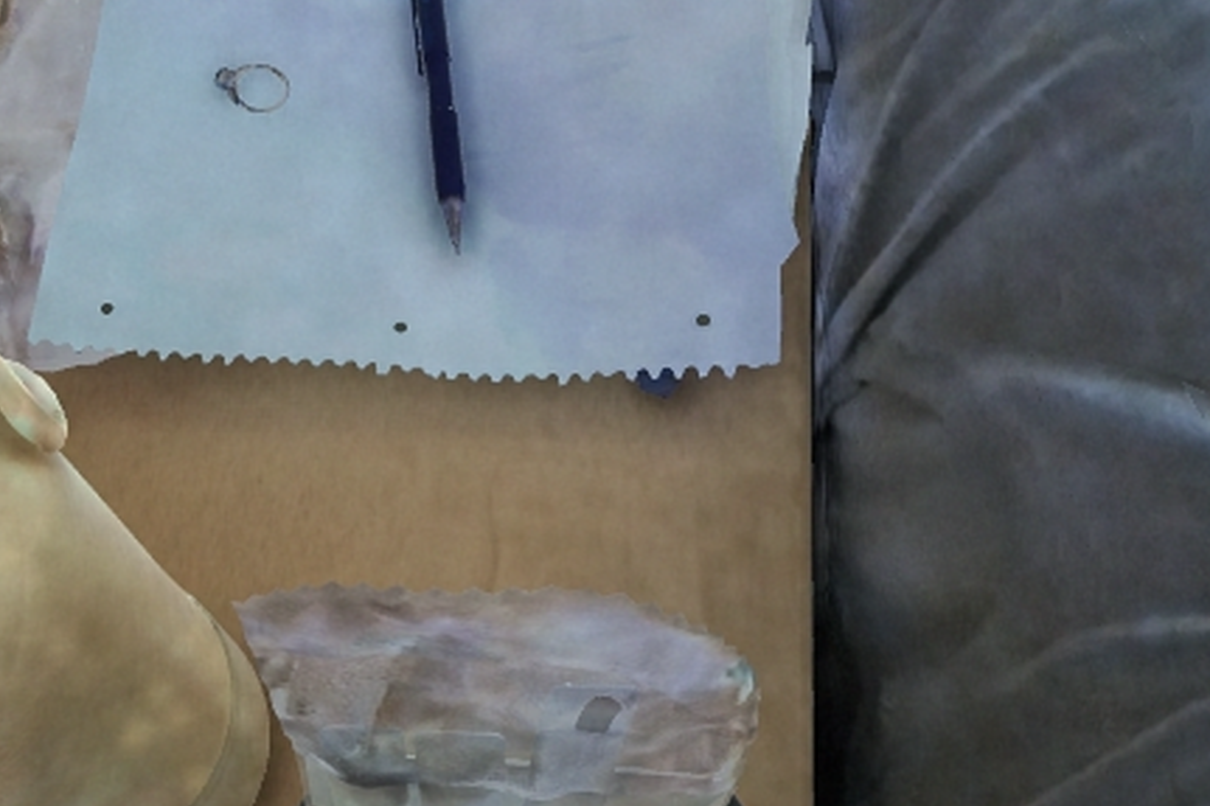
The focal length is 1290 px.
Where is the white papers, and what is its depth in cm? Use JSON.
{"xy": [332, 251], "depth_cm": 48.6}
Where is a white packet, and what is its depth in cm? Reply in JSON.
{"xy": [554, 776], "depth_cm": 14.0}
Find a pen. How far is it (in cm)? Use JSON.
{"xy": [439, 133], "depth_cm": 48.9}
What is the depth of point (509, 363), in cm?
45.5
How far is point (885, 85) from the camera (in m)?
0.424
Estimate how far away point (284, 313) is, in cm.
47.0
